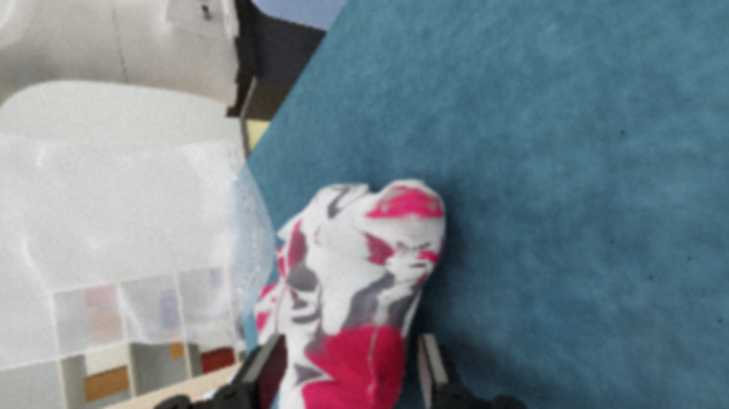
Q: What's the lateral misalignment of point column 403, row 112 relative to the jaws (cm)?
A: right 3
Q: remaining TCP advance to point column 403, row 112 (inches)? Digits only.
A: 2
